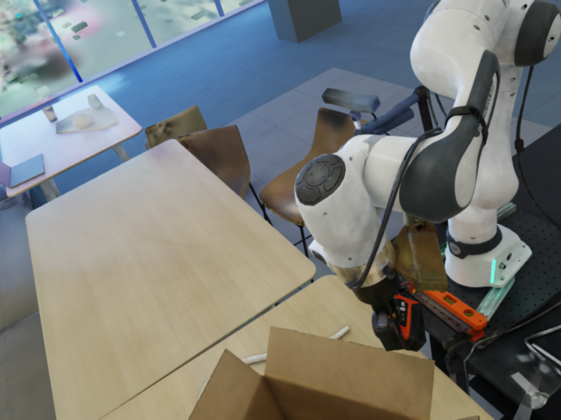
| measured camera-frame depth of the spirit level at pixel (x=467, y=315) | 113.5 centimeters |
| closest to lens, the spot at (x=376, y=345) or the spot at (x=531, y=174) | the spot at (x=376, y=345) |
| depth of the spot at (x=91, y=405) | 129.6 centimeters |
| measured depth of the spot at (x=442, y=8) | 66.6 centimeters |
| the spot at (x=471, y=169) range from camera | 52.7 centimeters |
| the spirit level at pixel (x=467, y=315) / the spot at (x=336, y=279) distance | 41.0 centimeters |
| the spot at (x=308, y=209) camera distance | 53.3 centimeters |
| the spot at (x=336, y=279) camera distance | 142.6 centimeters |
